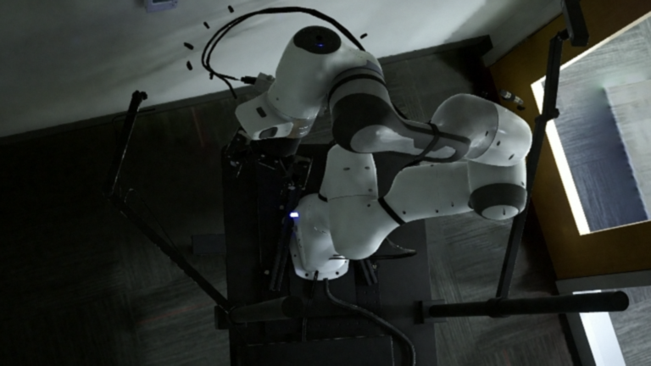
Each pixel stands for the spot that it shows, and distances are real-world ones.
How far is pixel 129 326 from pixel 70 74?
0.95 meters

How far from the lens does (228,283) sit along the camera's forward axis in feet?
6.15

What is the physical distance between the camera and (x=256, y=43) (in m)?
2.36

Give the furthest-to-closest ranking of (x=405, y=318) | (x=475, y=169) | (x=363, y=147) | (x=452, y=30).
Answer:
(x=452, y=30) > (x=405, y=318) > (x=475, y=169) > (x=363, y=147)

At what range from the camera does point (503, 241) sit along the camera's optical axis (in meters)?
3.05

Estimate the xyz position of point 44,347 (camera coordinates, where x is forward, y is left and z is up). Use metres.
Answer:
(2.559, 0.955, -0.560)

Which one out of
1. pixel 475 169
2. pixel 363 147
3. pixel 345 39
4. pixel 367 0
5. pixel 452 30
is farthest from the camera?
pixel 452 30

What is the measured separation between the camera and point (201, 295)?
2.72 metres

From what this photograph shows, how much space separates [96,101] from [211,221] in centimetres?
61.0

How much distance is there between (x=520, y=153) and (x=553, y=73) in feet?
1.51

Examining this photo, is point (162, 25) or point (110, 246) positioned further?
point (110, 246)

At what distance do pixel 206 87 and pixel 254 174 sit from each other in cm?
83.7

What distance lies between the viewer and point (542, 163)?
296.9 cm

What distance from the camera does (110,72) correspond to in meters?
2.24

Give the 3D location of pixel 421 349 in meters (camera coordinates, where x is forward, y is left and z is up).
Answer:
(1.959, -0.250, -0.433)

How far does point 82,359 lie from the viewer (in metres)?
2.58

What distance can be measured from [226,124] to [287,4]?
0.84 meters

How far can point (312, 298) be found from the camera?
6.227 ft

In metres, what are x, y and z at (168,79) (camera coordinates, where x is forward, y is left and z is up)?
(2.459, 0.514, 0.339)

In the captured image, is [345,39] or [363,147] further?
[345,39]

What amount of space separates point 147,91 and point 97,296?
2.424ft

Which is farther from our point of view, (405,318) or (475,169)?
(405,318)

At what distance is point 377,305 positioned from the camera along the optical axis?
1.94m
